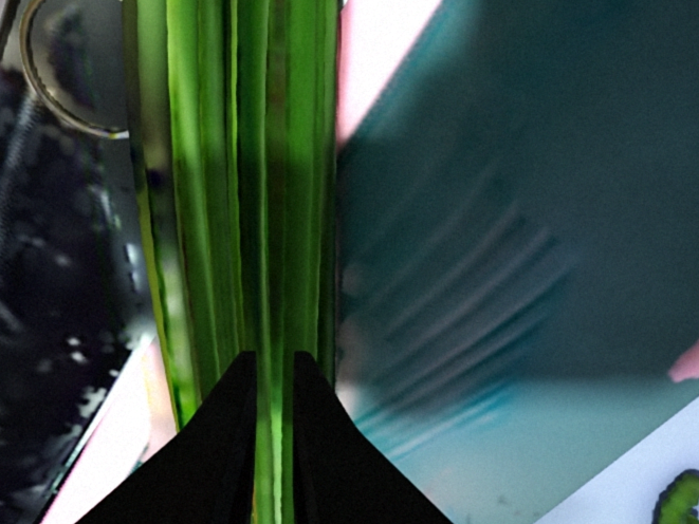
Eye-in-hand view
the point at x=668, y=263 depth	15.3 cm.
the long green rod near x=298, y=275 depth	12.7 cm.
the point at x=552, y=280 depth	15.2 cm.
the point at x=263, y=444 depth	15.6 cm.
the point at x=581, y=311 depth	15.8 cm.
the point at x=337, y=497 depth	6.4 cm.
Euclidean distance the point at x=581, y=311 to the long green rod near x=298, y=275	7.9 cm.
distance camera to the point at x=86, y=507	18.6 cm.
